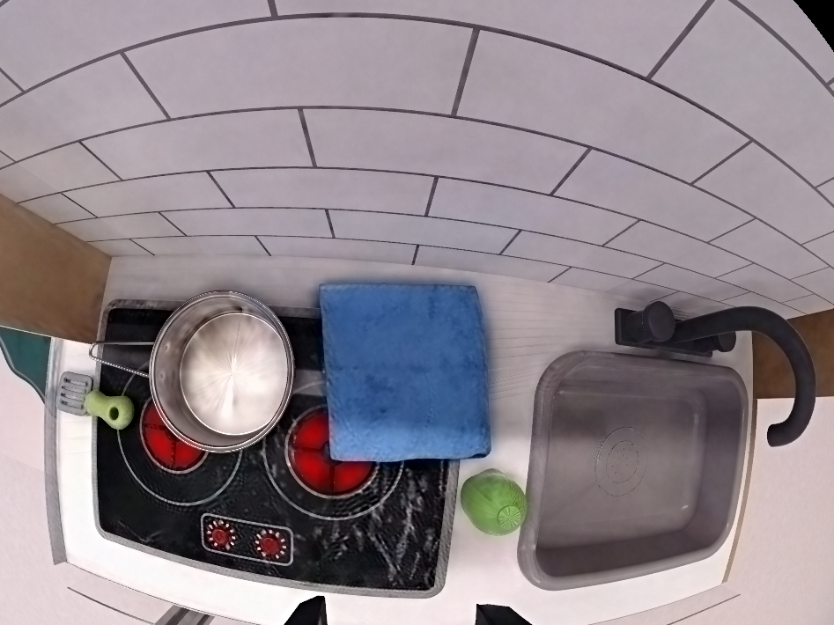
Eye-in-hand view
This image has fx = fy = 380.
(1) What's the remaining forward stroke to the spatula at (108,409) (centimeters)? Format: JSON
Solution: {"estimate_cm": 9.9}
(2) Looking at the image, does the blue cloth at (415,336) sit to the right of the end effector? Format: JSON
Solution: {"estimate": true}
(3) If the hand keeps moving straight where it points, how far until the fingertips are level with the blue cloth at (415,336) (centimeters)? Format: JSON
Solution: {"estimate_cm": 11.0}
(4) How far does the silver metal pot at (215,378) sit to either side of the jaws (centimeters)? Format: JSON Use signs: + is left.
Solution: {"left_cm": 11.9}
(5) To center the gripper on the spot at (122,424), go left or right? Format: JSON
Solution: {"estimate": "left"}
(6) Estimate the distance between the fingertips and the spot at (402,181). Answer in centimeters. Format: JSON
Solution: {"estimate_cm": 17.4}
